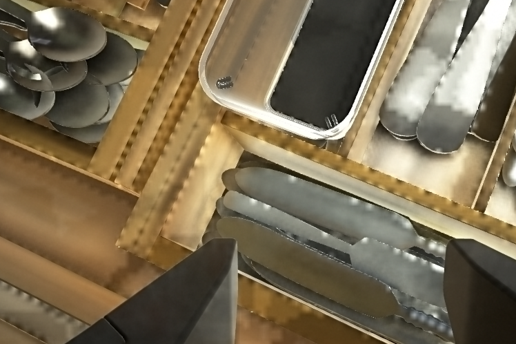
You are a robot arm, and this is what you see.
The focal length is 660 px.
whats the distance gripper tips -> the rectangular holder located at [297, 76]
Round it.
24 cm.
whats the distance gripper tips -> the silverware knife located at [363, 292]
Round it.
21 cm.
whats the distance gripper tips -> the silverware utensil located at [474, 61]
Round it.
25 cm.
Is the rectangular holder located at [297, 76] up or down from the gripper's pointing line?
Down.
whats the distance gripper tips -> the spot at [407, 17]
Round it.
24 cm.
